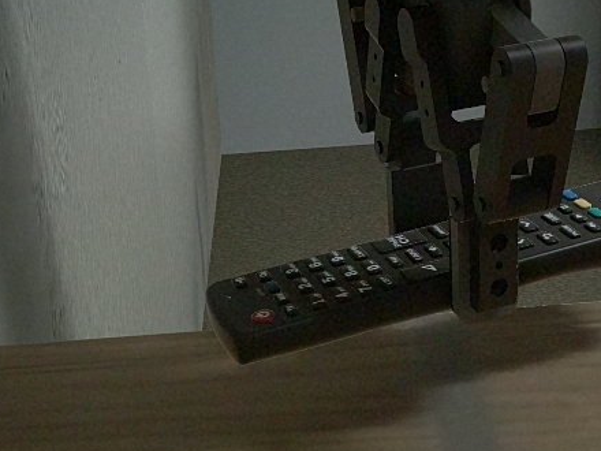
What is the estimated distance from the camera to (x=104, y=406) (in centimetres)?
42.6

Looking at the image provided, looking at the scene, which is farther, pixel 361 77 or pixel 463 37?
pixel 361 77

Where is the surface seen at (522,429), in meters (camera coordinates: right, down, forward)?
(0.073, 0.067, 0.394)

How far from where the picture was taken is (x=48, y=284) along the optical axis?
906 mm

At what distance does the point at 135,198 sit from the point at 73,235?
410 mm

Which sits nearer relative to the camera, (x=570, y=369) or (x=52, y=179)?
(x=570, y=369)

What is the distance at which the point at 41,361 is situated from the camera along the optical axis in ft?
1.508

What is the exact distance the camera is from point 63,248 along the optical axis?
3.183 ft

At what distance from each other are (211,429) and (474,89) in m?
0.145

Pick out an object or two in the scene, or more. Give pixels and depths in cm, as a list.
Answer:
- black tv remote [294, 299]: 39.8 cm

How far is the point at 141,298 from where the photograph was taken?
142.9 centimetres

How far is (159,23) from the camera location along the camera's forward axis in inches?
69.63

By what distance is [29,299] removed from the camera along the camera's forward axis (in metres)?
0.840

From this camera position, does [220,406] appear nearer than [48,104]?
Yes

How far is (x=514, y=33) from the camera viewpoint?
33.7 centimetres

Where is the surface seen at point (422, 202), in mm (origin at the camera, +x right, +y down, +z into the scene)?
(45, -8, 436)

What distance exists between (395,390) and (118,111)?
3.066 feet

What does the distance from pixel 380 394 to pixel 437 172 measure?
0.082m
